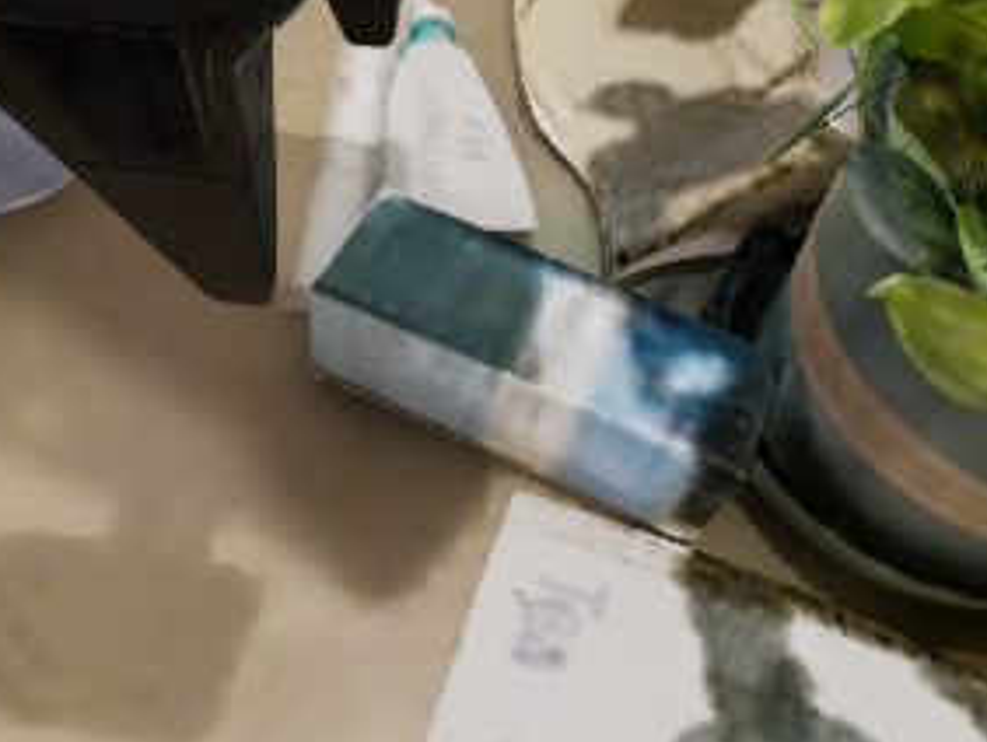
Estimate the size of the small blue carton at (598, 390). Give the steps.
Actual size ≈ 12.3 cm
Edge pixels: (322, 272), (755, 457)
Size in the image = √((755 - 322)² + (457 - 272)²) = 471 px
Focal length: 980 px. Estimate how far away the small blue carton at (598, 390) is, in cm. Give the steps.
Depth = focal length · actual size / size in the image = 980 · 12.3 / 471 = 25.6 cm
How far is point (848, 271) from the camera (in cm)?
23.8
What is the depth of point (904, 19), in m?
0.179
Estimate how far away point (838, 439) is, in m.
0.261
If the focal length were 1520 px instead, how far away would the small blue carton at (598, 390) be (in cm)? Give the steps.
Depth = focal length · actual size / size in the image = 1520 · 12.3 / 471 = 39.7 cm
